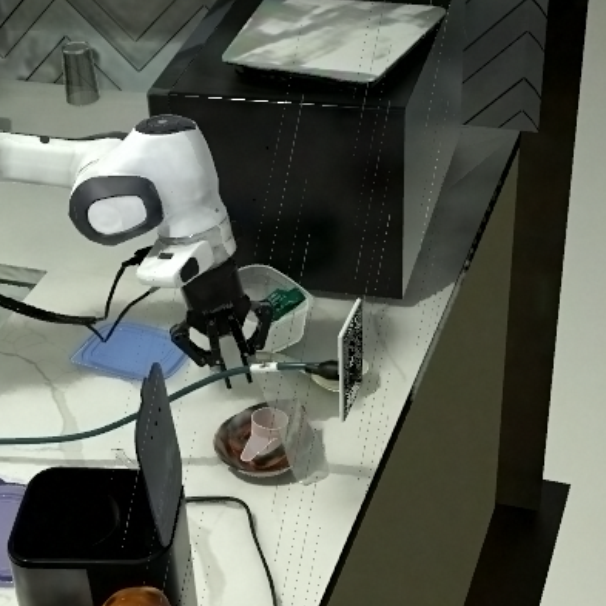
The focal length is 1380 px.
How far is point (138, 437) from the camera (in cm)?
123.8
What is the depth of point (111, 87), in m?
2.744
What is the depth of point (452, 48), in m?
2.224
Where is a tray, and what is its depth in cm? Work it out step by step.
Pixel: (275, 56)
Opposite edges: (236, 37), (411, 50)
Apparent span = sqrt((411 - 236)**2 + (50 - 37)**2) = 175 px
Physical span ~ 25.9 cm
Distance = focal length * physical span / apparent span = 1380 * 25.9 / 175 = 204.2 cm
